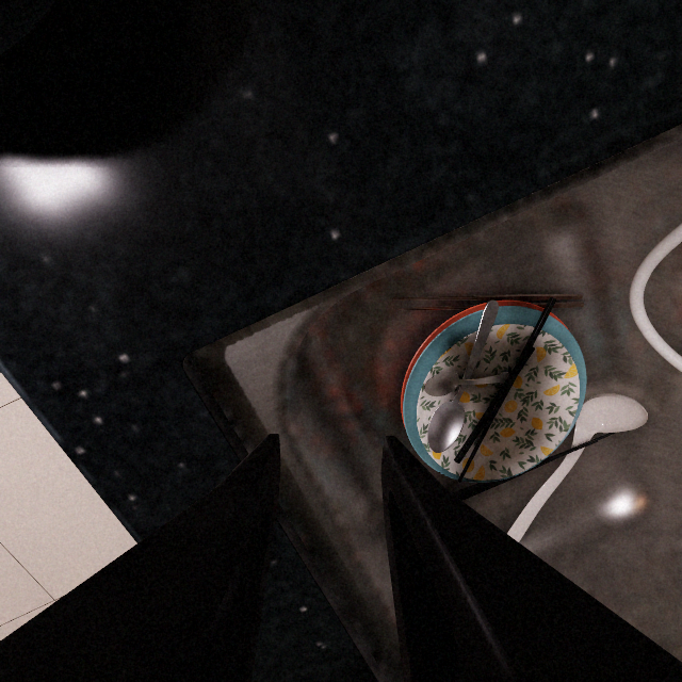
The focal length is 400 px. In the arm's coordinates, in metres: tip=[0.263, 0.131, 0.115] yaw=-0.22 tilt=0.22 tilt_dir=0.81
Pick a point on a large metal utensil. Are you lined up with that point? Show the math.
Large metal utensil: pixel (448, 416)
Spot straight below the gripper: (306, 330)
Error right in the image ≈ 0.175 m
Error up in the image ≈ -0.147 m
Image right, in the arm's axes = (cos(yaw), sin(yaw)) = (cos(-0.22), sin(-0.22)) = (0.976, -0.218)
Image up, in the arm's axes = (-sin(yaw), cos(yaw)) = (0.218, 0.976)
Move = error right × image right + error up × image up = 0.175 × (0.976, -0.218) + (-0.147) × (0.218, 0.976) = (0.139, -0.182) m
New position = tip + move = (0.263, 0.131) + (0.139, -0.182) = (0.402, -0.051) m
Length of the move = √(0.139² + (-0.182)²) = 0.229 m
Lined up (within 0.02 m)? 0.229 ≥ 0.02, so no
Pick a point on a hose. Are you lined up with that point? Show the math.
Hose: pixel (658, 256)
Spot straight below the gripper: (306, 330)
Error right in the image ≈ 0.292 m
Error up in the image ≈ 0.048 m
Image right, in the arm's axes = (cos(yaw), sin(yaw)) = (cos(-0.22), sin(-0.22)) = (0.976, -0.218)
Image up, in the arm's axes = (-sin(yaw), cos(yaw)) = (0.218, 0.976)
Move = error right × image right + error up × image up = 0.292 × (0.976, -0.218) + 0.048 × (0.218, 0.976) = (0.295, -0.017) m
New position = tip + move = (0.263, 0.131) + (0.295, -0.017) = (0.558, 0.114) m
Length of the move = √(0.295² + (-0.017)²) = 0.295 m
Lined up (within 0.02 m)? 0.295 ≥ 0.02, so no
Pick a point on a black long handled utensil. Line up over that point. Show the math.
Black long handled utensil: pixel (549, 303)
Spot straight below the gripper: (306, 330)
Error right in the image ≈ 0.269 m
Error up in the image ≈ -0.010 m (as if seen from straight overhead; perspective puts the point's pixel above the landing spot)
Image right, in the arm's axes = (cos(yaw), sin(yaw)) = (cos(-0.22), sin(-0.22)) = (0.976, -0.218)
Image up, in the arm's axes = (-sin(yaw), cos(yaw)) = (0.218, 0.976)
Move = error right × image right + error up × image up = 0.269 × (0.976, -0.218) + (-0.010) × (0.218, 0.976) = (0.260, -0.068) m
New position = tip + move = (0.263, 0.131) + (0.260, -0.068) = (0.523, 0.063) m
Length of the move = √(0.260² + (-0.068)²) = 0.269 m
Already lined up (within 0.02 m)? 0.269 ≥ 0.02, so no
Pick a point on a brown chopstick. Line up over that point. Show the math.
Brown chopstick: pixel (529, 298)
Spot straight below the gripper: (306, 330)
Error right in the image ≈ 0.265 m
Error up in the image ≈ -0.010 m (as if seen from straight overhead; perspective puts the point's pixel above the landing spot)
Image right, in the arm's axes = (cos(yaw), sin(yaw)) = (cos(-0.22), sin(-0.22)) = (0.976, -0.218)
Image up, in the arm's axes = (-sin(yaw), cos(yaw)) = (0.218, 0.976)
Move = error right × image right + error up × image up = 0.265 × (0.976, -0.218) + (-0.010) × (0.218, 0.976) = (0.256, -0.068) m
New position = tip + move = (0.263, 0.131) + (0.256, -0.068) = (0.519, 0.063) m
Length of the move = √(0.256² + (-0.068)²) = 0.265 m
Already lined up (within 0.02 m)? 0.265 ≥ 0.02, so no
